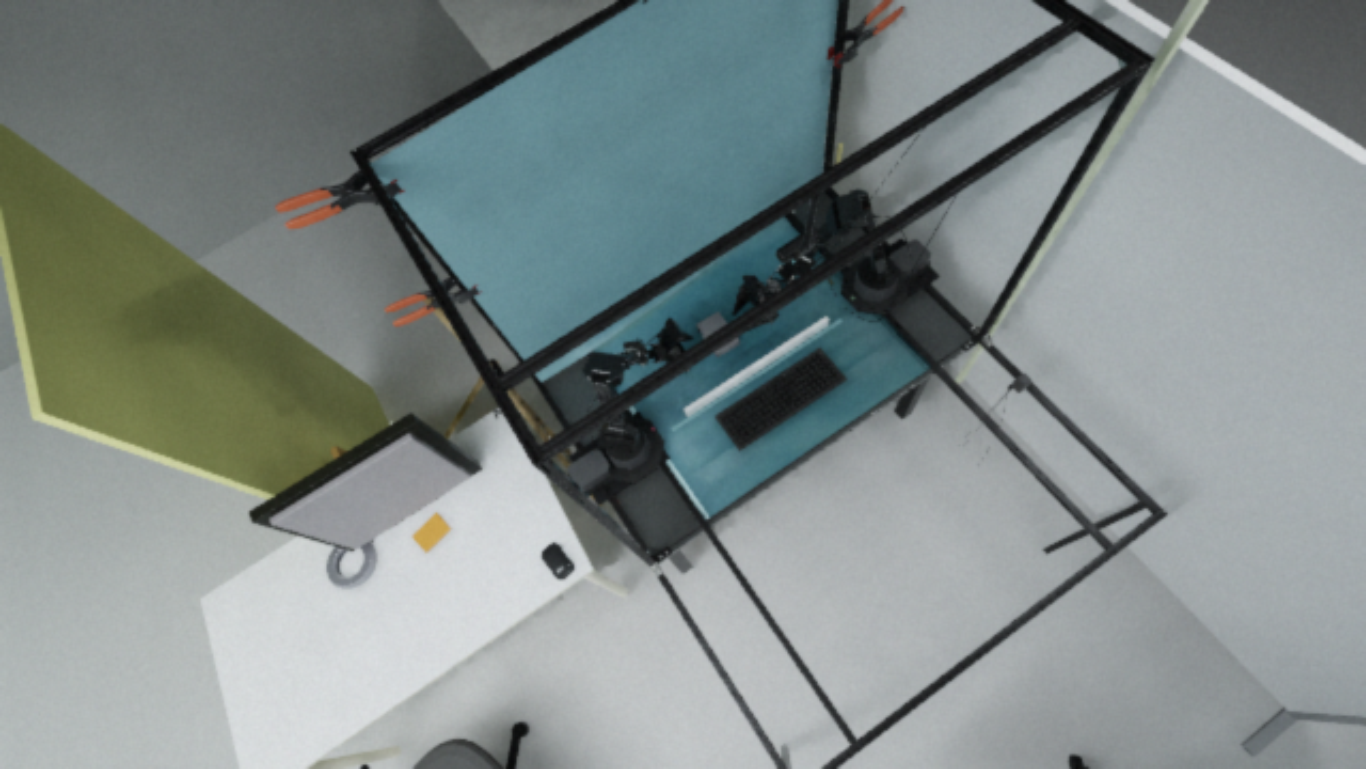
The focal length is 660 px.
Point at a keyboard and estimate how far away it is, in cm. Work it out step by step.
Location: (763, 402)
Edge pixels: (727, 433), (833, 363)
Apparent size = √((833 - 727)² + (433 - 363)²) = 127 px
Real size ≈ 39.6 cm
Distance = focal length × real size / apparent size = 660 × 39.6 / 127 = 205.8 cm
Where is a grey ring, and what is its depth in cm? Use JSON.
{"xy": [366, 575], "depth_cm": 197.6}
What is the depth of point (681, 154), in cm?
178.0
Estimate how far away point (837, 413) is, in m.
2.00
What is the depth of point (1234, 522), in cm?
187.9
